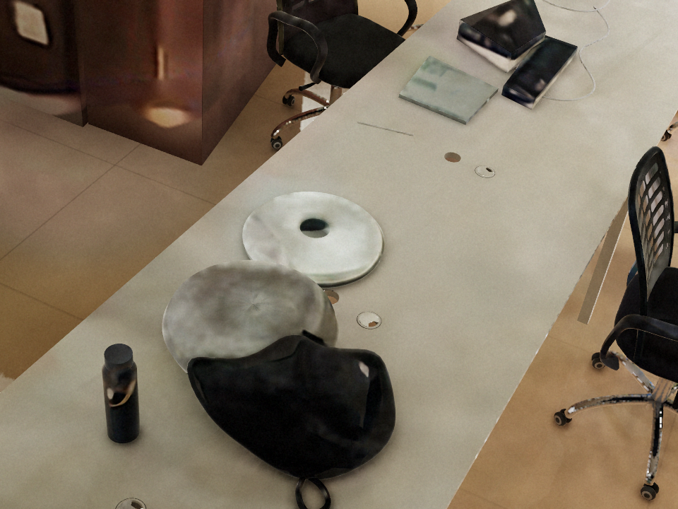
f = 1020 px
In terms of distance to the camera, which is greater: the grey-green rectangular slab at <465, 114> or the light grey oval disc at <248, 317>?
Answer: the grey-green rectangular slab
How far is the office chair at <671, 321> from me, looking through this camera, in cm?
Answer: 309 cm
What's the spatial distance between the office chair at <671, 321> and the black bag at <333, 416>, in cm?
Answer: 135 cm
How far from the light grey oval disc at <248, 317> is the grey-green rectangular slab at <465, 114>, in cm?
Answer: 132 cm
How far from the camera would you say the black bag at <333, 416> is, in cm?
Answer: 223 cm
